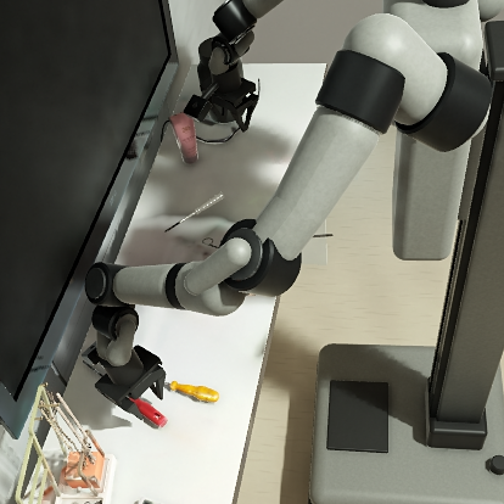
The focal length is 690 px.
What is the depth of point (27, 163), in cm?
104.3
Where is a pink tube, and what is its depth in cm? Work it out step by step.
Position in the image: (178, 121)
Edge pixels: (178, 113), (193, 155)
Apparent span = sqrt((193 - 178)^2 + (155 - 113)^2) = 45 px
Physical span: about 10.5 cm
Depth = focal length * physical span / apparent span = 690 * 10.5 / 45 = 161.0 cm
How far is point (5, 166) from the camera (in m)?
0.98
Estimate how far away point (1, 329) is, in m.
1.03
